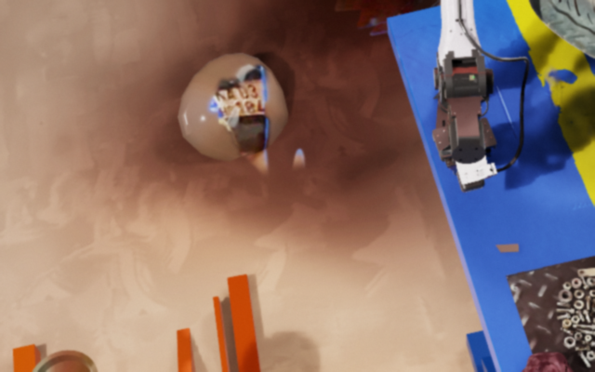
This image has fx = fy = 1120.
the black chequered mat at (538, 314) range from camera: 1.9 m.
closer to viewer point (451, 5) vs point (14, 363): Point (451, 5).
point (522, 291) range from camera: 2.0 m.
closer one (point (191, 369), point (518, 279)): Point (518, 279).
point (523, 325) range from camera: 1.9 m.
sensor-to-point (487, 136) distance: 2.0 m.
